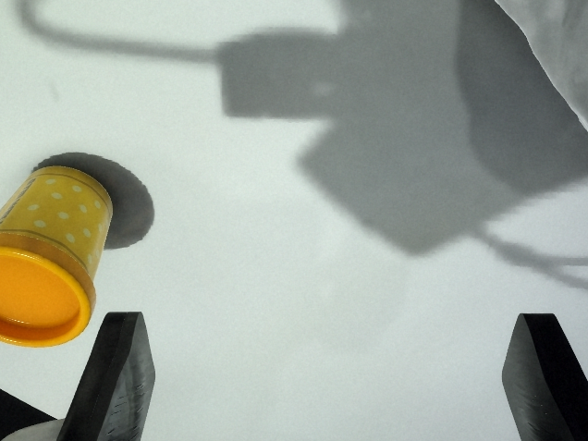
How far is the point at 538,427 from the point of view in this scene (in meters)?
0.11

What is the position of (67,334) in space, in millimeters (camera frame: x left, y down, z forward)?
(82, 41, 220)

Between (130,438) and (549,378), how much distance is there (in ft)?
0.26

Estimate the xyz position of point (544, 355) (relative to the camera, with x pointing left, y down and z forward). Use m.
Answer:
(-0.047, 0.026, 0.113)

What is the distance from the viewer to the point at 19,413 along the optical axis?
1706 millimetres

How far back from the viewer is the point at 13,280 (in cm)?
21.3

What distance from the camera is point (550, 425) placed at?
0.11 m

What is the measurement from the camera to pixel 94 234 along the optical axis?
0.747 ft

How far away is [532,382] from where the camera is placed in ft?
0.37

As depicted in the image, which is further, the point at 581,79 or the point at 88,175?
the point at 88,175

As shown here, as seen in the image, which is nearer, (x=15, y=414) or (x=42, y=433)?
(x=42, y=433)

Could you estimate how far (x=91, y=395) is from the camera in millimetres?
107

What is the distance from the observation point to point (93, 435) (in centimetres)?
10.0

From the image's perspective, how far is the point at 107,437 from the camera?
0.349 ft

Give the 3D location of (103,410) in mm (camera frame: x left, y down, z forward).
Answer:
(33, 33, 104)

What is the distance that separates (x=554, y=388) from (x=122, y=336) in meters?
0.08

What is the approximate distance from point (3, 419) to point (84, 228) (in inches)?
69.80

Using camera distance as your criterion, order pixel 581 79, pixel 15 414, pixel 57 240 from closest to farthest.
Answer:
pixel 581 79 < pixel 57 240 < pixel 15 414

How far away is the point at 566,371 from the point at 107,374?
0.09m

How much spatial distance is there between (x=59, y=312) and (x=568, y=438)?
0.594 ft

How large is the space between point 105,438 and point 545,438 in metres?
0.08

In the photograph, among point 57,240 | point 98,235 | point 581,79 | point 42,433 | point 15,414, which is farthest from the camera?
point 15,414

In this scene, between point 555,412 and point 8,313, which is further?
point 8,313
